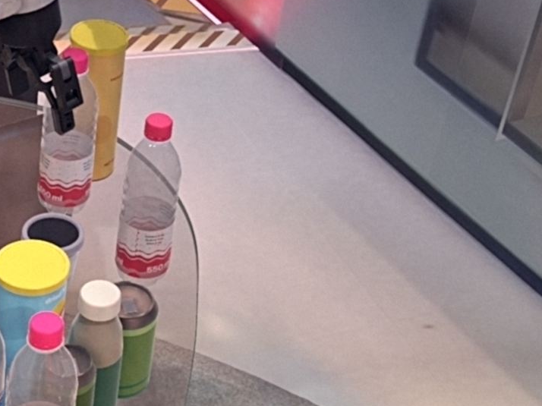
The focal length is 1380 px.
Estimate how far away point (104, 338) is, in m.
1.336
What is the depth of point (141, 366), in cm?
142.6
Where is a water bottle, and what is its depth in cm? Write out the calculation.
Pixel: (136, 257)
Endpoints: (121, 195), (176, 202)
Span in the image = √((176 − 121)² + (202 − 195)²) = 55 px
Actual span ≈ 6.2 cm
Depth = focal length × actual span / span in the image = 1380 × 6.2 / 55 = 155.6 cm
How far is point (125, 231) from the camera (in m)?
1.554
